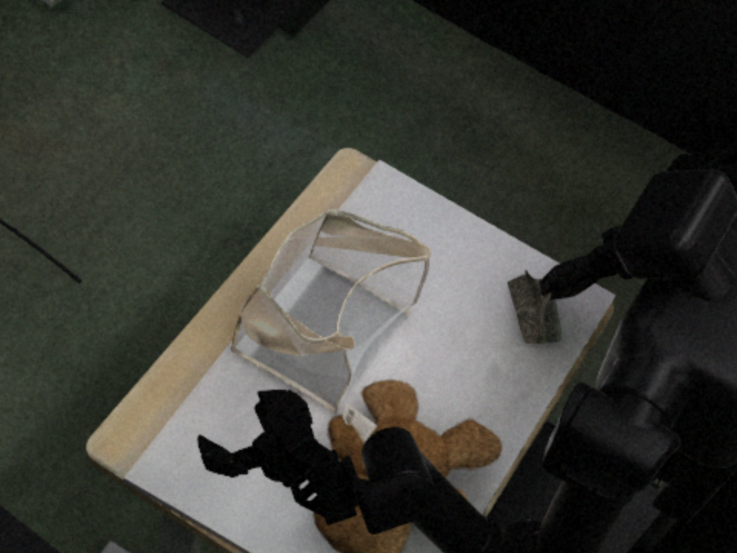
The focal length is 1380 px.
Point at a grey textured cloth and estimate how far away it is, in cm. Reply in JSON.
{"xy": [534, 325], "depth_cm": 242.2}
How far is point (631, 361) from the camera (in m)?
1.717
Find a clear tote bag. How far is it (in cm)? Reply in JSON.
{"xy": [326, 341], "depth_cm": 213.3}
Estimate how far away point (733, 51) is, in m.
2.970
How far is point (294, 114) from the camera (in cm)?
344.8
